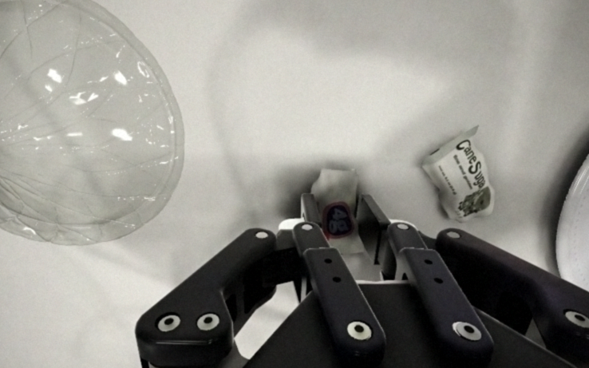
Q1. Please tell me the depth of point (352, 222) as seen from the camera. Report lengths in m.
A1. 0.164m

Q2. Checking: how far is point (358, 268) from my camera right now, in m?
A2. 0.191m

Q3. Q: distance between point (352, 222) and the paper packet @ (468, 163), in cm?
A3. 6.8cm

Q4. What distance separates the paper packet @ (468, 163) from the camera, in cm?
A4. 15.9cm

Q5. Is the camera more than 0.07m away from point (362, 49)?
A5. Yep

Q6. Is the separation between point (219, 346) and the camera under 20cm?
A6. Yep

